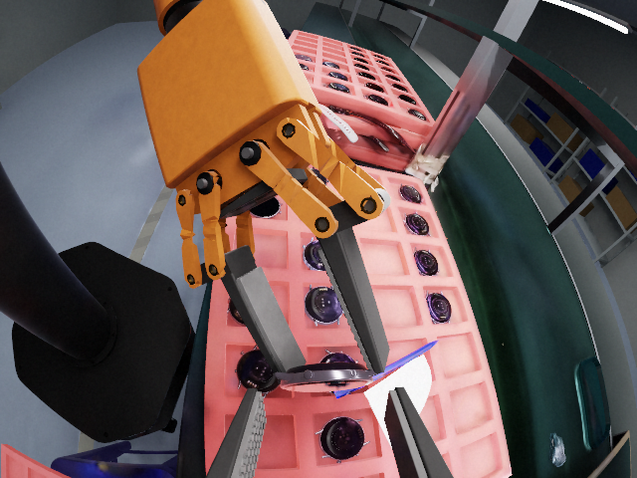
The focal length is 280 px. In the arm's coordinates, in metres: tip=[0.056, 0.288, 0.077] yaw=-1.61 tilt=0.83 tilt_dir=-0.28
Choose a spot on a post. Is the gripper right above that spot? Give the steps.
Post: pixel (456, 108)
Going straight down, the gripper lands at: (286, 409)
Gap right in the image ~ 0.208 m
Gap up in the image ~ 0.374 m
Image right, in the arm's axes = (cos(yaw), sin(yaw)) = (cos(-1.61), sin(-1.61)) = (-0.039, -0.999)
Image up, in the arm's axes = (-sin(yaw), cos(yaw)) = (0.999, -0.039)
Move = gap right * image right + gap up * image up = 0.208 * (-0.039, -0.999) + 0.374 * (0.999, -0.039) = (0.366, -0.222) m
Target = tip + move = (0.056, 0.288) + (0.366, -0.222) = (0.422, 0.066) m
Length of the move = sqrt(0.366**2 + (-0.222)**2) = 0.428 m
Lined up (within 0.02 m)? 0.428 >= 0.02, so no
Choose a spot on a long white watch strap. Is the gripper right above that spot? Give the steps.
Long white watch strap: pixel (352, 135)
Going straight down, the gripper lands at: (286, 409)
Gap right in the image ~ 0.073 m
Gap up in the image ~ 0.379 m
Image right, in the arm's axes = (cos(yaw), sin(yaw)) = (cos(-1.61), sin(-1.61)) = (-0.039, -0.999)
Image up, in the arm's axes = (-sin(yaw), cos(yaw)) = (0.999, -0.039)
Move = gap right * image right + gap up * image up = 0.073 * (-0.039, -0.999) + 0.379 * (0.999, -0.039) = (0.376, -0.088) m
Target = tip + move = (0.056, 0.288) + (0.376, -0.088) = (0.432, 0.200) m
Length of the move = sqrt(0.376**2 + (-0.088)**2) = 0.386 m
Lined up (within 0.02 m)? 0.386 >= 0.02, so no
